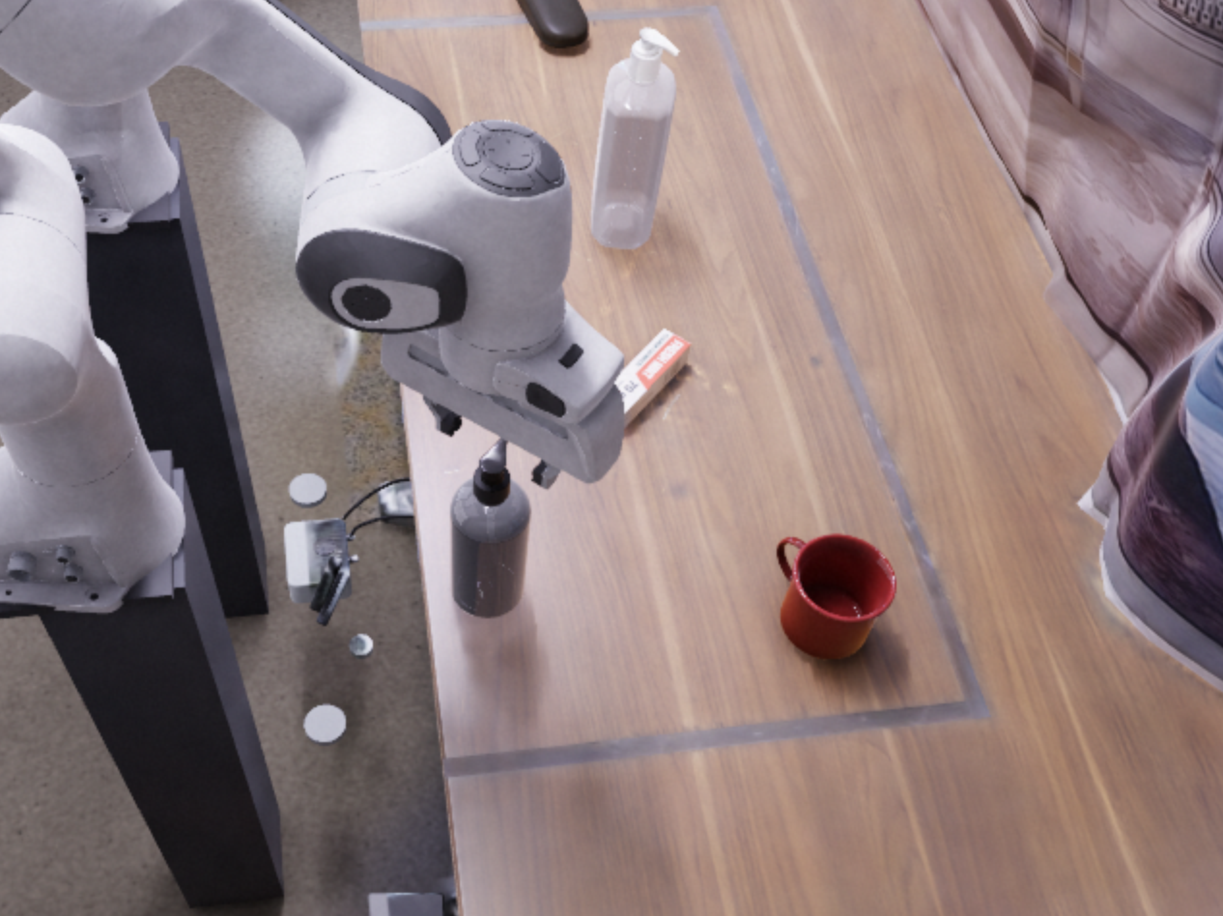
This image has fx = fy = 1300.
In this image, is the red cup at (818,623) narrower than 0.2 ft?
No
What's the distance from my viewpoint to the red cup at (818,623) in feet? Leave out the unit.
3.8
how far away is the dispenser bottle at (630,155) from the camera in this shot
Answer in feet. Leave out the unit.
4.4
